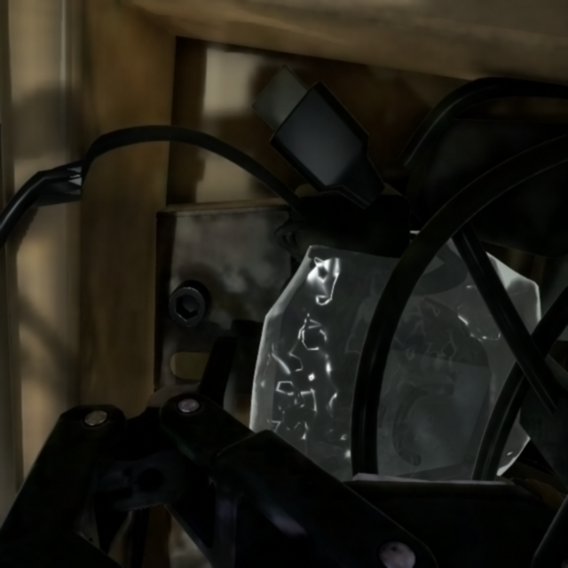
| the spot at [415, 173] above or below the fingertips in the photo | Above |
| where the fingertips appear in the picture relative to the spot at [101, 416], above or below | Above |
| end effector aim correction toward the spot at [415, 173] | 1 cm right; 6 cm up |
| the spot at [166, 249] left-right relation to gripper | Left |
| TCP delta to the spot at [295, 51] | 3 cm left; 9 cm up; 2 cm forward |
